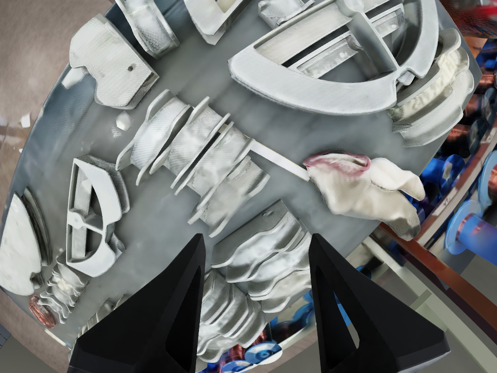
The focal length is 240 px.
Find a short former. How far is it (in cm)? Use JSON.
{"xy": [233, 151], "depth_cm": 23.4}
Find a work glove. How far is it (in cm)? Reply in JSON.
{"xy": [343, 178], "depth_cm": 24.8}
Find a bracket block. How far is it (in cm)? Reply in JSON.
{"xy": [119, 62], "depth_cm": 20.2}
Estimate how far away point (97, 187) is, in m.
0.235
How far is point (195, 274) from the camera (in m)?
0.103
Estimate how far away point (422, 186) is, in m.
0.262
